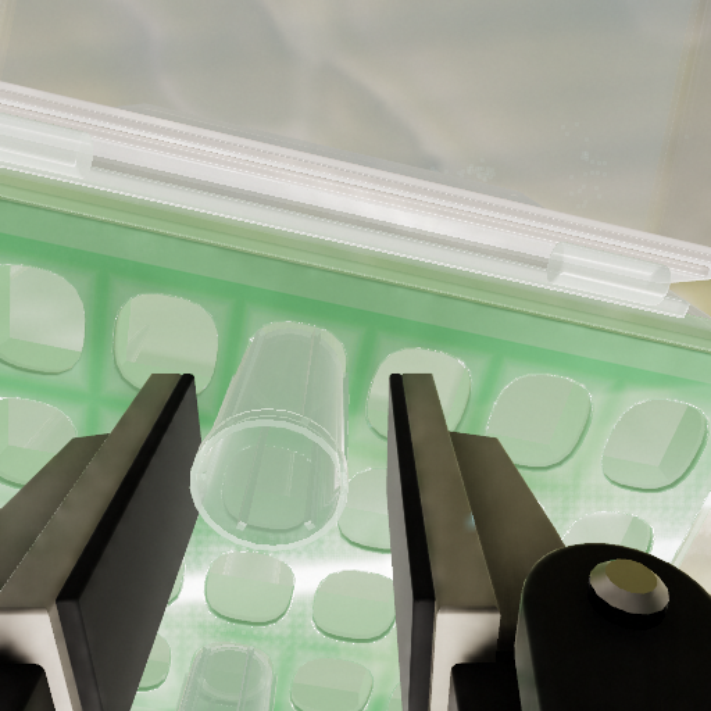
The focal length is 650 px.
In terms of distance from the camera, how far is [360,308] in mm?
80

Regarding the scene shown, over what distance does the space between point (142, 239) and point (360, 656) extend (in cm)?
7.2

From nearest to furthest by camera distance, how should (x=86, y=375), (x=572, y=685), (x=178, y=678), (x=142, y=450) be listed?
1. (x=572, y=685)
2. (x=142, y=450)
3. (x=86, y=375)
4. (x=178, y=678)

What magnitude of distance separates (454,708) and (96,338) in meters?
0.060

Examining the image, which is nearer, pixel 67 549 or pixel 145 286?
pixel 67 549

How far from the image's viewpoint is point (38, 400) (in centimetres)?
8.5

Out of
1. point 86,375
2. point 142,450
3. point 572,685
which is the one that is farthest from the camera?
point 86,375

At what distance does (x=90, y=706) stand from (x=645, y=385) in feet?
0.233

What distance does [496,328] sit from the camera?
0.081 metres

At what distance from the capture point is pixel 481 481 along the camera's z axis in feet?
0.202

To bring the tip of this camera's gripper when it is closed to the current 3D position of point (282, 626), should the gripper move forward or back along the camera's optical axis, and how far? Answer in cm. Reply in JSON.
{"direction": "forward", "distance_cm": 2.3}

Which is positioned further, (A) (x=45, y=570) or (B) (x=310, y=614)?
(B) (x=310, y=614)

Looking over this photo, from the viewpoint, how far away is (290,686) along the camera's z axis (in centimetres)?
10.7

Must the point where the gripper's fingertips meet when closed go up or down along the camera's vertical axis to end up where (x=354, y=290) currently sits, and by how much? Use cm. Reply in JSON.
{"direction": "up", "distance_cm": 1.8}

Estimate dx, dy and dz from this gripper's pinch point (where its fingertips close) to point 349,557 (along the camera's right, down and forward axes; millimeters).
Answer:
(6, 20, 17)

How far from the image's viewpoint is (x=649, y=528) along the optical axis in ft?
0.311

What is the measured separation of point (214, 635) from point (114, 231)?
64 millimetres

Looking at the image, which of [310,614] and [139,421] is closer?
[139,421]

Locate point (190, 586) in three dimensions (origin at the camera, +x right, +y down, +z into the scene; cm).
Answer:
(-2.5, 3.5, 9.8)

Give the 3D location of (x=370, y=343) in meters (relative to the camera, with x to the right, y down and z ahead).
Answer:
(0.002, -0.001, 0.082)

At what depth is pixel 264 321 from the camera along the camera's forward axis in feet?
0.265

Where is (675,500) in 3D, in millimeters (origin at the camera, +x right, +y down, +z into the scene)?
(45, 20, 92)

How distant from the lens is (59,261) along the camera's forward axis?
7.8 centimetres

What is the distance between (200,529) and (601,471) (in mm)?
57

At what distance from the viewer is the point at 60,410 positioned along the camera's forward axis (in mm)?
86

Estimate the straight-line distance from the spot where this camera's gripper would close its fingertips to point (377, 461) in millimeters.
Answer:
15
